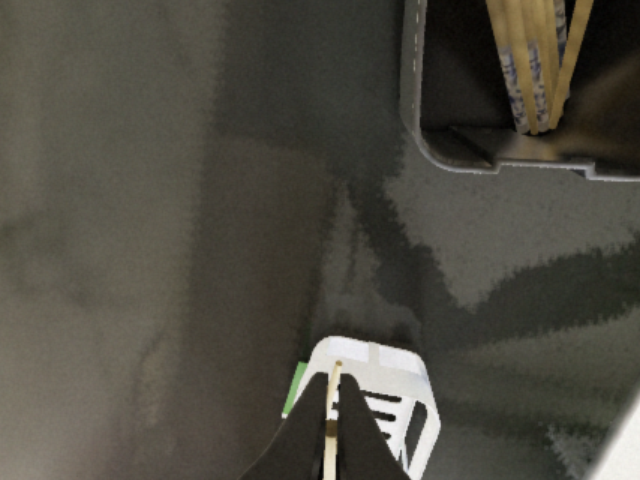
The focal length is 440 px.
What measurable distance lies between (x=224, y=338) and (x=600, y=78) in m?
0.309

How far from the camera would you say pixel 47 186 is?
335 millimetres

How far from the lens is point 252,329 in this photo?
1.163ft

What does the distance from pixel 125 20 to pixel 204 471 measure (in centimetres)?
37.4

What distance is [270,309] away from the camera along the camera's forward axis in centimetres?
34.7

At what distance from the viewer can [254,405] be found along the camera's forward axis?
378 mm

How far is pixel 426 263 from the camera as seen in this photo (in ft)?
1.056

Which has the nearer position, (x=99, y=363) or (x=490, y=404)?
(x=490, y=404)

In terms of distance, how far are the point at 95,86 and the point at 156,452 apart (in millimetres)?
314

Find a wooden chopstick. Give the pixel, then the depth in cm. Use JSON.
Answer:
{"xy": [580, 15], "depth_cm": 21.0}

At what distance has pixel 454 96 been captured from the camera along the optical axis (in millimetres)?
281

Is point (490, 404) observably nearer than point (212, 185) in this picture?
No

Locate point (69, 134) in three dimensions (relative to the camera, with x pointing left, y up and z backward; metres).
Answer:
(0.178, 0.075, -0.320)

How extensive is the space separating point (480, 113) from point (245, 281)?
205mm

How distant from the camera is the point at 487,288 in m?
0.323

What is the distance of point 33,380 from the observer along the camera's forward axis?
0.394m

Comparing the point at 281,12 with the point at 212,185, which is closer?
the point at 281,12

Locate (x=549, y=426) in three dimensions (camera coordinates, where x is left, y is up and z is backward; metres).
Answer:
(-0.187, -0.152, -0.354)
